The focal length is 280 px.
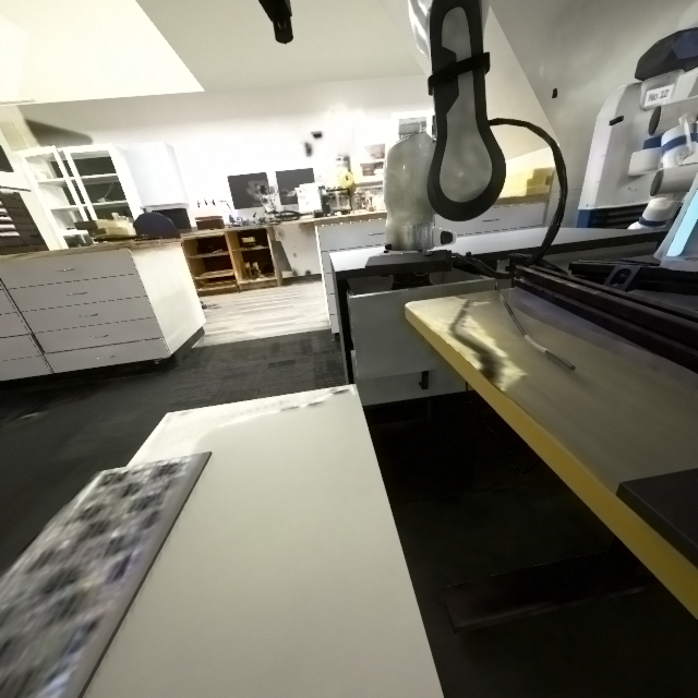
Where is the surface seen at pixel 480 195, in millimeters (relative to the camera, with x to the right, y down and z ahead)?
(172, -201, 372)

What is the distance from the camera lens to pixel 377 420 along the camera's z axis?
1253mm

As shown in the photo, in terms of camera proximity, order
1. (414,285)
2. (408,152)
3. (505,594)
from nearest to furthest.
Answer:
(408,152)
(414,285)
(505,594)

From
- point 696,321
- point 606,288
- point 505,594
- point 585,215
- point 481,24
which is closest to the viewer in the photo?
point 696,321

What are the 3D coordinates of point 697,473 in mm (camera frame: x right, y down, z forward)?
(139, 50, 113)

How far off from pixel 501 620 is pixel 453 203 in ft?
2.665

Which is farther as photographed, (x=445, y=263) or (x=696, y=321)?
(x=445, y=263)

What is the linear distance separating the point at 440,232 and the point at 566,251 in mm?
336

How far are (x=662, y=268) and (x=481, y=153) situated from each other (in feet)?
0.779

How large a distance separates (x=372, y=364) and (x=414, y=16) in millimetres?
502

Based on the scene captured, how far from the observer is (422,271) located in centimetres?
45.9

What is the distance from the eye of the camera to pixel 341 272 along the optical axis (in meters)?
0.603

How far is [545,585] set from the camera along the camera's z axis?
2.058 ft

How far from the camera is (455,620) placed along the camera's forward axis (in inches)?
23.61

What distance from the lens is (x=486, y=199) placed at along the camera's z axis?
379mm

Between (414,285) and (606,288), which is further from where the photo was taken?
(414,285)

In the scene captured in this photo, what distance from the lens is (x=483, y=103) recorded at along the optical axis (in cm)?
34.6

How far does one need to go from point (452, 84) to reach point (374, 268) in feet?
0.804

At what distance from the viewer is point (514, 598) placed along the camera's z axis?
615 millimetres

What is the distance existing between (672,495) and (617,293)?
0.666 feet

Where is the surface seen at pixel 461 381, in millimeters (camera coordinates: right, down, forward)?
(295, 84, 743)

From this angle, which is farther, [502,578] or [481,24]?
[502,578]

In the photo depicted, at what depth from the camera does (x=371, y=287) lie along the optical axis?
81.5cm
